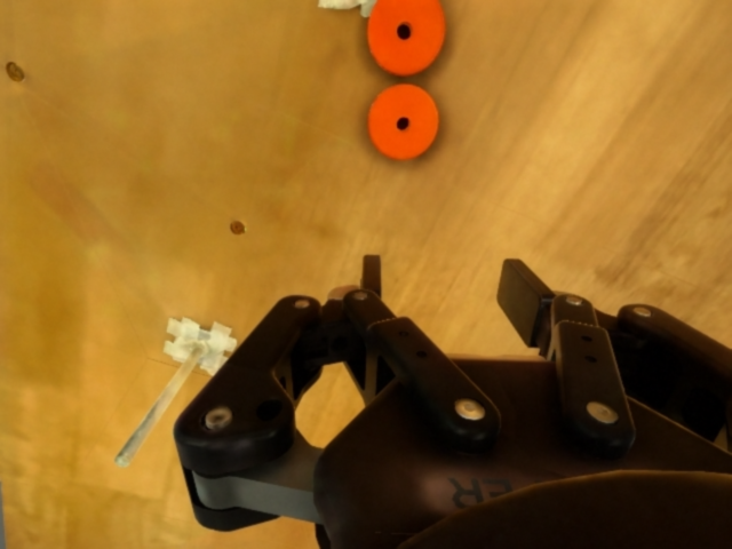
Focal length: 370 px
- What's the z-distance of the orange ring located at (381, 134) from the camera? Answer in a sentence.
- I'd estimate 19.8 centimetres.
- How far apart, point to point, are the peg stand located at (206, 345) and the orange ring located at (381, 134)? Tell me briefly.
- approx 19.1 centimetres
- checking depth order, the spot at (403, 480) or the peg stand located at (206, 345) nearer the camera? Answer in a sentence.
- The spot at (403, 480) is nearer.
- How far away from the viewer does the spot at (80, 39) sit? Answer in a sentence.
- I'd estimate 19.0 centimetres.
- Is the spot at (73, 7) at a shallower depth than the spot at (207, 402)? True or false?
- False
